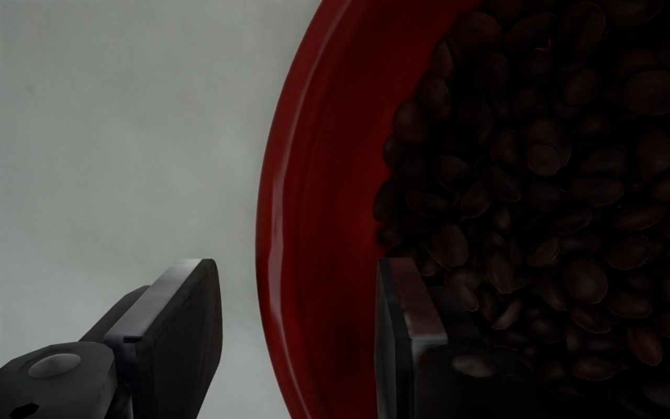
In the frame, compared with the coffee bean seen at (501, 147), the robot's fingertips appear lower.
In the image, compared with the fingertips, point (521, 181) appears higher.
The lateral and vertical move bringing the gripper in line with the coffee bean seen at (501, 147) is 4.2 centimeters right and 3.0 centimeters up.
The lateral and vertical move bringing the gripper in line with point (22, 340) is 12.1 centimeters left and 5.9 centimeters down.
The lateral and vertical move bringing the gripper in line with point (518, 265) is 4.8 centimeters right and 0.4 centimeters up.
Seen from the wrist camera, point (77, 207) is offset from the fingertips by 8.7 centimeters left.
